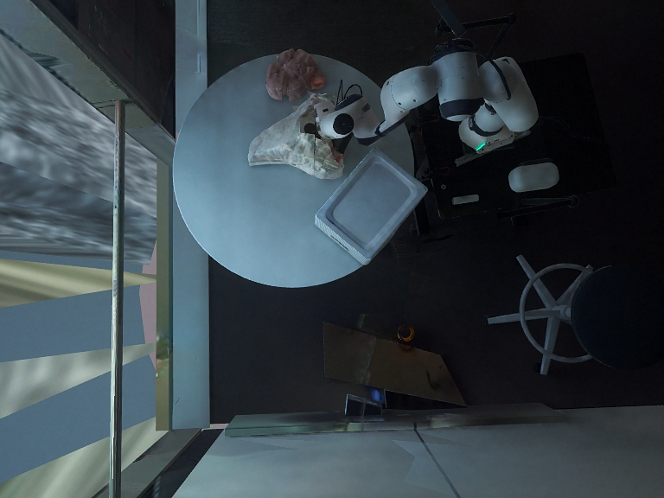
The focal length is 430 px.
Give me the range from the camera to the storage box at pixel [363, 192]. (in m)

~1.63 meters.

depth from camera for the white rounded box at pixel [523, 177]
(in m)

~1.71 meters.

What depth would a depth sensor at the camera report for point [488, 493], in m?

~1.46 meters.

